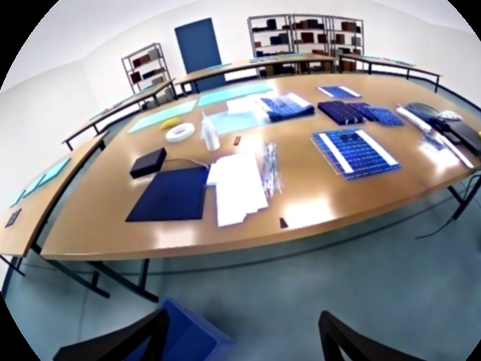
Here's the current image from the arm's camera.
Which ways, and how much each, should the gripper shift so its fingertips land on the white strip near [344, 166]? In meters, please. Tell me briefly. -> That's 0.218 m right, 0.072 m up and 0.321 m forward.
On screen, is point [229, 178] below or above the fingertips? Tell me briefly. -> In the camera image, point [229, 178] is above the fingertips.
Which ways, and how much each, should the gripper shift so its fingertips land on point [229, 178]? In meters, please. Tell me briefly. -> That's 0.046 m left, 0.038 m up and 0.336 m forward.
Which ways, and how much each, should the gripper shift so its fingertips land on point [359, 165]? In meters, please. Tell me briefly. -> That's 0.257 m right, 0.076 m up and 0.318 m forward.
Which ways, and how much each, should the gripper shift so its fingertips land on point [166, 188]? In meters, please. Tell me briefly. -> That's 0.215 m left, 0.013 m up and 0.357 m forward.
